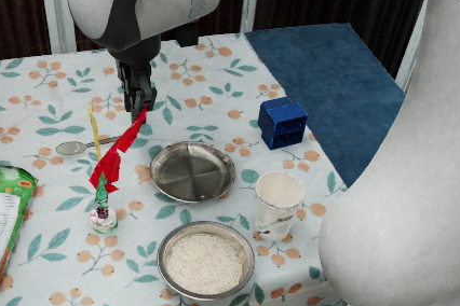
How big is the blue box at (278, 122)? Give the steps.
Actual size ≈ 9.0 cm
Opposite edges: (259, 128), (307, 115)
Apparent size = √((307 − 259)² + (128 − 115)²) = 50 px
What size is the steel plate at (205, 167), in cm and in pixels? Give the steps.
Actual size ≈ 13.9 cm
Opposite edges: (149, 172), (236, 172)
Apparent size = 236 − 149 = 87 px
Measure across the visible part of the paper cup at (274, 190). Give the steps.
Actual size ≈ 7.1 cm
Opposite edges: (255, 190), (304, 190)
Apparent size = 304 − 255 = 49 px
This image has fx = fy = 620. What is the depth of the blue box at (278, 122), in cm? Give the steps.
Depth = focal length × actual size / apparent size = 620 × 9.0 / 50 = 111.6 cm
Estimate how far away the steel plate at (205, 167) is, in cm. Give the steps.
Depth = focal length × actual size / apparent size = 620 × 13.9 / 87 = 99.1 cm
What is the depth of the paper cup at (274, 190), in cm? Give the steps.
Depth = focal length × actual size / apparent size = 620 × 7.1 / 49 = 89.8 cm
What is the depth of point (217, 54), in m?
1.219
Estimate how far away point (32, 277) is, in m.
0.837
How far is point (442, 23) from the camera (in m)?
0.399
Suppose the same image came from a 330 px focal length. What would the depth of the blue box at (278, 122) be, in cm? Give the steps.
Depth = focal length × actual size / apparent size = 330 × 9.0 / 50 = 59.4 cm
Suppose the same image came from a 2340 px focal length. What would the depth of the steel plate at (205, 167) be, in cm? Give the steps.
Depth = focal length × actual size / apparent size = 2340 × 13.9 / 87 = 373.9 cm
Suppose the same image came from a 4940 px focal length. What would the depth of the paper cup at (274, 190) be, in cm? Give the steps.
Depth = focal length × actual size / apparent size = 4940 × 7.1 / 49 = 715.8 cm
